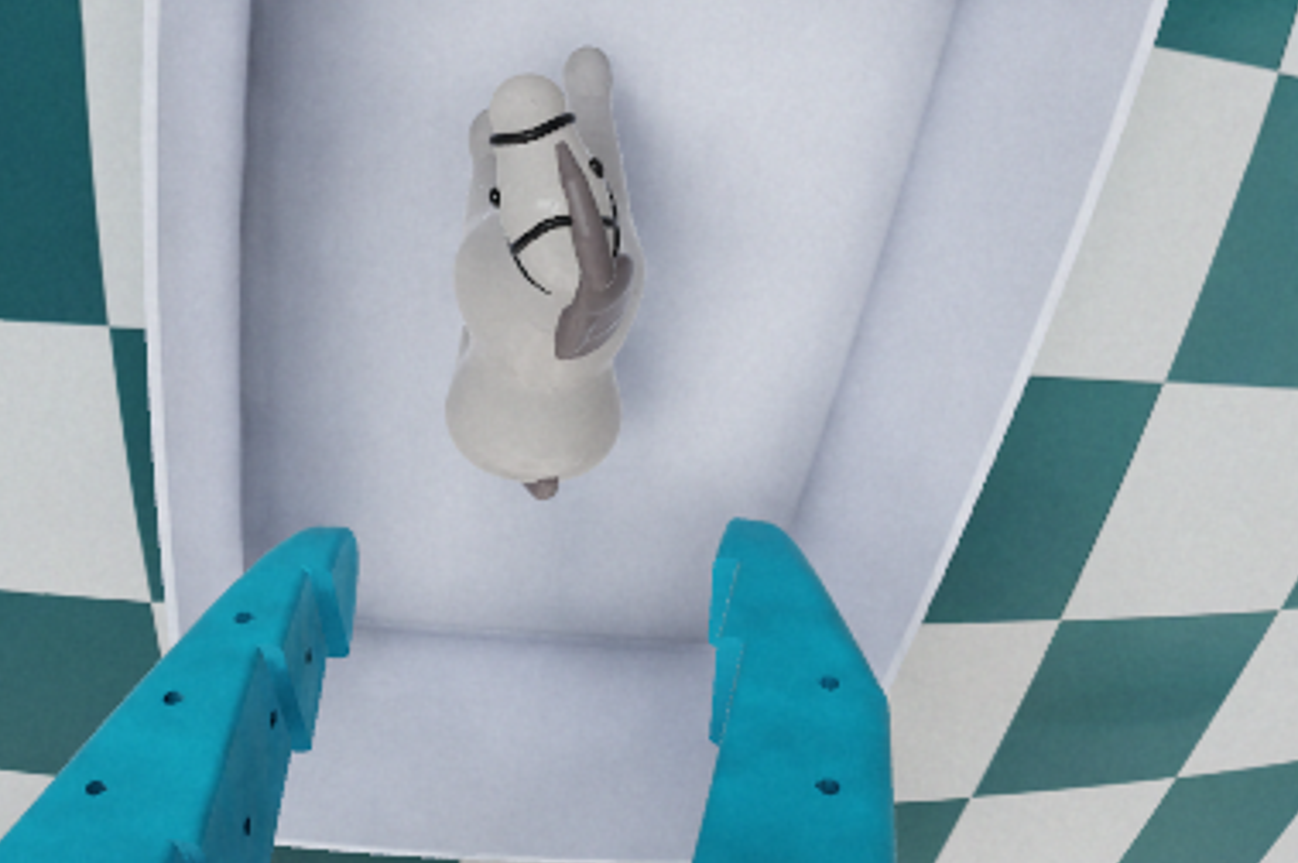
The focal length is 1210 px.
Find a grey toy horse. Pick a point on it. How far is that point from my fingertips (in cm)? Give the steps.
Where the fingertips would meet: at (526, 536), depth ≈ 11.1 cm
Grey toy horse: at (549, 416), depth ≈ 13.3 cm
Ahead = object depth − fingertip depth = 13.3 − 11.1 = 2.2 cm
Right of the fingertips ≈ 0.1 cm
Down from the fingertips ≈ -1.0 cm
Straight-line distance = √(ahead² + right² + down²) = √(2.2² + 0.1² + (-1.0)²) = 2.4 cm
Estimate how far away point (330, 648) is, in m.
0.105
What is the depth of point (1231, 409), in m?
0.199
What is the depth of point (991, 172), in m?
0.138
